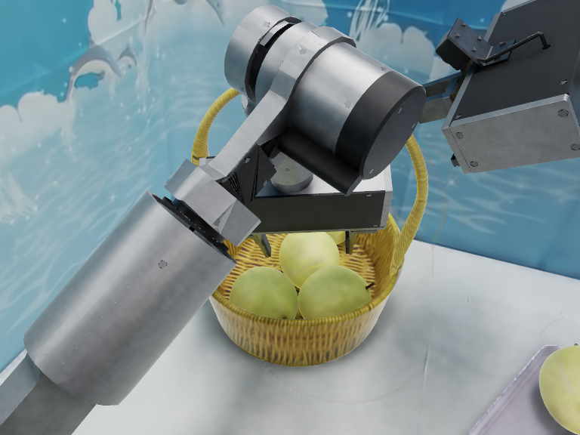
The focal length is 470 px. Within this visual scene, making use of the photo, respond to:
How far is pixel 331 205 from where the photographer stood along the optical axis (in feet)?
1.28

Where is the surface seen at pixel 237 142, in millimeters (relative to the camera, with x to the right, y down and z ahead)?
(-26, -37, 230)

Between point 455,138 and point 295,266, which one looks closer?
point 455,138

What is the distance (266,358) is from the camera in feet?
1.68

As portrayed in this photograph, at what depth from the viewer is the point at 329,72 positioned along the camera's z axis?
22.1 centimetres

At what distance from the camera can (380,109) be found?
21.0 centimetres

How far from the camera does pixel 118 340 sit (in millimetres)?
212

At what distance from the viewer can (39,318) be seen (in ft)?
0.73

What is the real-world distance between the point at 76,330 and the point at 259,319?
0.26 m

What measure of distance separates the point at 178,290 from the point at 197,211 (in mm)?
38

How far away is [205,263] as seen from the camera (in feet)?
0.72

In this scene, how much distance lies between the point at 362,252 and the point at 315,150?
0.43 m

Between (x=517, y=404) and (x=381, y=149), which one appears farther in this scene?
(x=517, y=404)

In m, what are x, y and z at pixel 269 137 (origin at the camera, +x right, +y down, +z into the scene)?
(-0.010, -0.040, 0.237)

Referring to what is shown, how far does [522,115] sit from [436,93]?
0.428 ft

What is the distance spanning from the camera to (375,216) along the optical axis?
0.41 m

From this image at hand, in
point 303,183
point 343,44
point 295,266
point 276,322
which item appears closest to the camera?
point 343,44

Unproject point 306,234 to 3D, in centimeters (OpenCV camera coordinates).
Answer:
(1.9, 2.0, 56.2)

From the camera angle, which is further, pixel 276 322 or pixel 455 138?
pixel 276 322

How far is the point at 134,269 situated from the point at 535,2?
0.36m

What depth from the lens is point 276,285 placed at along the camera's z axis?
49.9 centimetres

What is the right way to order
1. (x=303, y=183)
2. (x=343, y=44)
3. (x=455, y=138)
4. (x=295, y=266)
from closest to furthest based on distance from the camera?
(x=343, y=44) < (x=455, y=138) < (x=303, y=183) < (x=295, y=266)

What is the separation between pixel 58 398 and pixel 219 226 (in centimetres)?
11.5
